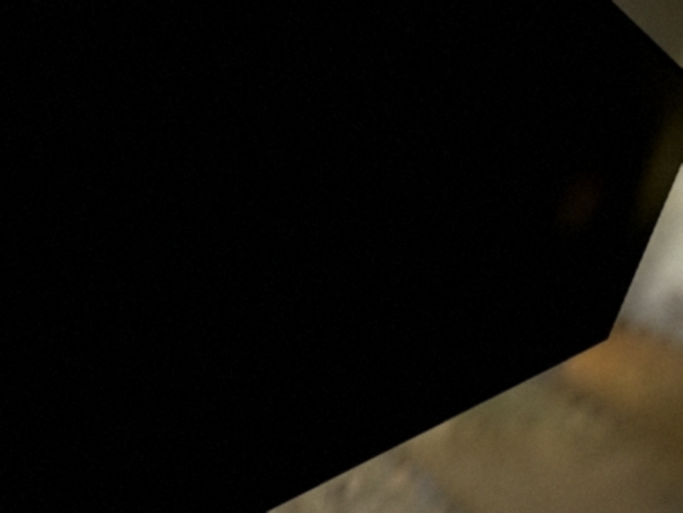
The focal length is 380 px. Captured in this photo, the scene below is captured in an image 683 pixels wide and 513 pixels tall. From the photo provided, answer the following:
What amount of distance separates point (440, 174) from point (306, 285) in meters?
0.846

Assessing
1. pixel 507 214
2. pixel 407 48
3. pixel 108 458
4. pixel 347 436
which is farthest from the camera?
pixel 507 214

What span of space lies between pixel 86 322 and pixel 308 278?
0.765 meters

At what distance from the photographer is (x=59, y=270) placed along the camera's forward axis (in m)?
1.031

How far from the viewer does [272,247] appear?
55.28 inches

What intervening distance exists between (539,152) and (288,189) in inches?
66.98

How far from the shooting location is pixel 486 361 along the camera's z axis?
2.825 metres

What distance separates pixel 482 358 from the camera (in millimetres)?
2769

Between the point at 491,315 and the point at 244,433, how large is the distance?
5.896ft

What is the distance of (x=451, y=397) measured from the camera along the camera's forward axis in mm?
2687

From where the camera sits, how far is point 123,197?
106.2 centimetres

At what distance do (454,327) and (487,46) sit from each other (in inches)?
61.01

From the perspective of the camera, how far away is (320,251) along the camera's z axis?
5.068ft

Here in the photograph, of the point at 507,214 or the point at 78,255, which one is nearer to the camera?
the point at 78,255

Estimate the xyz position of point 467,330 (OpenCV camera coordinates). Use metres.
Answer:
(0.829, 0.487, 2.496)

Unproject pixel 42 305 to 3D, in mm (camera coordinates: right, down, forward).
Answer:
(-816, 133, 1034)

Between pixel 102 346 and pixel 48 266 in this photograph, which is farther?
pixel 102 346

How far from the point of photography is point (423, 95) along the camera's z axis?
158.7cm

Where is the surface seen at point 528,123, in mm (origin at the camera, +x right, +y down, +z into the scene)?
(1043, -738, 2111)

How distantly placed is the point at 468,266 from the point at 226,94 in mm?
1653

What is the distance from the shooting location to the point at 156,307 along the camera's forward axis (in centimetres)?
122.3

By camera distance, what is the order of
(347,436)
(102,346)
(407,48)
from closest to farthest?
1. (102,346)
2. (407,48)
3. (347,436)
